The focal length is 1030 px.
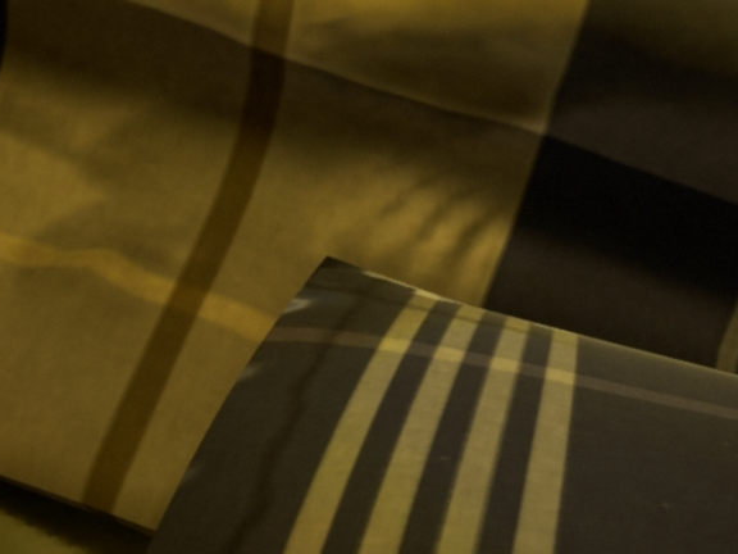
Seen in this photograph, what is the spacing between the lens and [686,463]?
6.89 inches

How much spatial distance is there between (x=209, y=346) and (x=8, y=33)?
0.101 m

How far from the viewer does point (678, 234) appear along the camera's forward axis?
10.24 inches

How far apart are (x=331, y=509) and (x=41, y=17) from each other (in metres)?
0.169

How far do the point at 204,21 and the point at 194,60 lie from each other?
0.013m

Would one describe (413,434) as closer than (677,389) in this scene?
Yes

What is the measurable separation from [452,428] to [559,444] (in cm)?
1.9

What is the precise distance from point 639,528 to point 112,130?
0.591ft

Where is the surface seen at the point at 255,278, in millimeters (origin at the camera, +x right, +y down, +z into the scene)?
(-29, 1, 267)

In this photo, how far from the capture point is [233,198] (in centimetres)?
27.2

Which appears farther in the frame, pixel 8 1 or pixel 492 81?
pixel 8 1

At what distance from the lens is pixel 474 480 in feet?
0.552

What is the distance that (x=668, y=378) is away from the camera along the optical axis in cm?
21.7

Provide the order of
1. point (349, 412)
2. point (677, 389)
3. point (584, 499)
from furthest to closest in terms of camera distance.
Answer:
point (677, 389) > point (349, 412) > point (584, 499)

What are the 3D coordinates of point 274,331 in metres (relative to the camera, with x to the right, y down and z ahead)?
(-0.020, 0.012, 0.221)

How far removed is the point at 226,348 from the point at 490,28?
101 millimetres

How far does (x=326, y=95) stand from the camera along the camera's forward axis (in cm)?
26.1

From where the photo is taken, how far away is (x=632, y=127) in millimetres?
247

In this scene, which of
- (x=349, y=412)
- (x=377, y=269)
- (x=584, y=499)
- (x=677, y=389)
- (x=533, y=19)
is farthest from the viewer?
(x=377, y=269)

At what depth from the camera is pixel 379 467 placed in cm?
17.3

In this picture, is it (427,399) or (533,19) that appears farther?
(533,19)

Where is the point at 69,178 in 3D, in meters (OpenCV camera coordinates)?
(-0.079, -0.026, 0.276)

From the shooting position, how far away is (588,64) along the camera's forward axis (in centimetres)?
23.9
